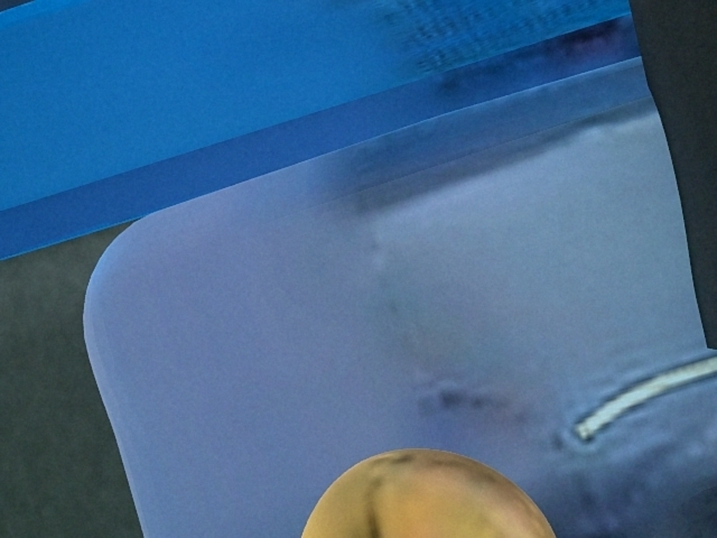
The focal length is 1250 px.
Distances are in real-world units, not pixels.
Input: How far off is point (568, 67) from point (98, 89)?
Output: 12.9 in
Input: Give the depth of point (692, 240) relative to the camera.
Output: 16.7 in
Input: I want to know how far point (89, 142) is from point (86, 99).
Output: 3.6 in
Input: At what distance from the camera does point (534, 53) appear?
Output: 33.3 in
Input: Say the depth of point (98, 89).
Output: 26.8 in
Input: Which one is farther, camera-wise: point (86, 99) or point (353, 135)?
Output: Point (353, 135)
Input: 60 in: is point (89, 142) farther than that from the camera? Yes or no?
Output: No
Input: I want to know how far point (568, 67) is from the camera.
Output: 33.2 in
